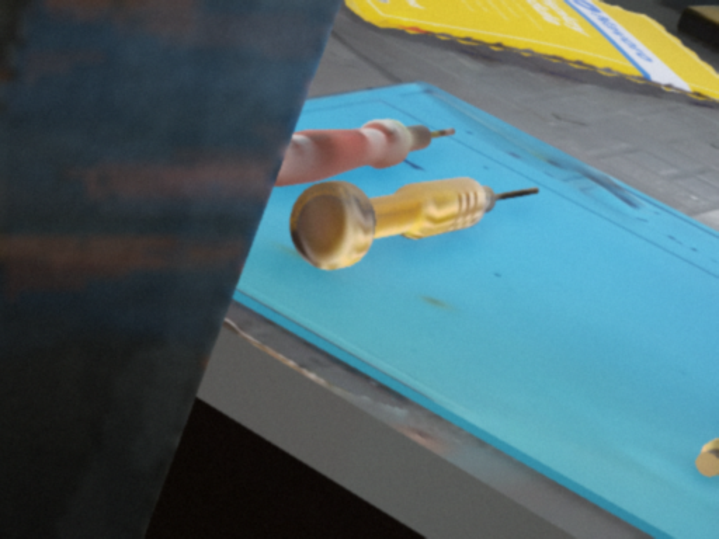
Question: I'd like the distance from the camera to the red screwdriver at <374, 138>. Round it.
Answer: Somewhere near 0.74 metres.

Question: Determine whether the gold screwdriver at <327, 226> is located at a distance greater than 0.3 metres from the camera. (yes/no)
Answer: Yes.

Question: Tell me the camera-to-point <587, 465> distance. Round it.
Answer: Point <587, 465> sits about 0.60 metres away.

